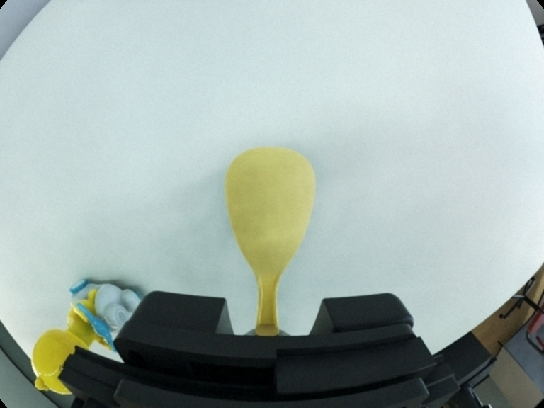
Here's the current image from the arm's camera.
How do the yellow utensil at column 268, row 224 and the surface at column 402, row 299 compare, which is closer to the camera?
the yellow utensil at column 268, row 224
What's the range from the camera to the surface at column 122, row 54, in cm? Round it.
12 cm
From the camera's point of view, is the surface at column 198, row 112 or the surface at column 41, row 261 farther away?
the surface at column 41, row 261
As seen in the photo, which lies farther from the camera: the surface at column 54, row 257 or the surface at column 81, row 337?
the surface at column 54, row 257
